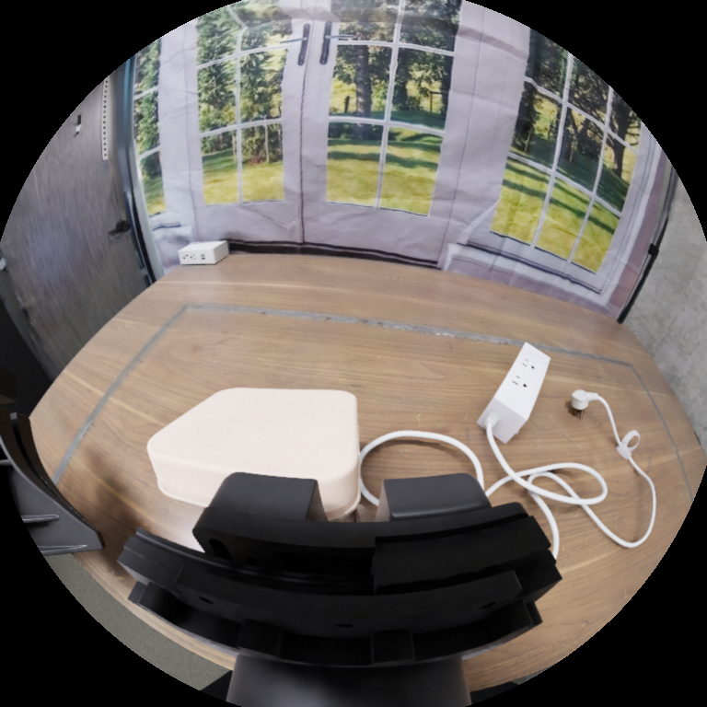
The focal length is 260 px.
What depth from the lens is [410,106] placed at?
33.0 cm

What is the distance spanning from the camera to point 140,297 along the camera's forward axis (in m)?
0.464

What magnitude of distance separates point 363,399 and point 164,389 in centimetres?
26.7

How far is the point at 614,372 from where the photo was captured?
0.342 meters

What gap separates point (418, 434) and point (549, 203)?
0.613 m

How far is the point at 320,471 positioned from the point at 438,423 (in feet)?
0.721

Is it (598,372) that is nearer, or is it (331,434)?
(331,434)

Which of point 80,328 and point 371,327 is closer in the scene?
point 371,327

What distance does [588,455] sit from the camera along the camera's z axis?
21.9 centimetres

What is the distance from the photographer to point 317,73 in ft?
0.941

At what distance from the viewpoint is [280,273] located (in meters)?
0.532

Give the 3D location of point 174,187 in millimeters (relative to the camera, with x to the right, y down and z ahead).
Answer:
(-495, -459, 477)

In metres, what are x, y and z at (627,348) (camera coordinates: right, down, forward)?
(0.763, -0.014, 0.416)

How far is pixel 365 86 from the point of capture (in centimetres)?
30.8

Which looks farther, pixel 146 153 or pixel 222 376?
pixel 146 153

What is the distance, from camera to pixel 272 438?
3.95 inches

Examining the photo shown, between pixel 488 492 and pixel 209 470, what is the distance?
0.795ft

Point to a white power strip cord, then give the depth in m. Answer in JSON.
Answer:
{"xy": [580, 402], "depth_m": 0.248}
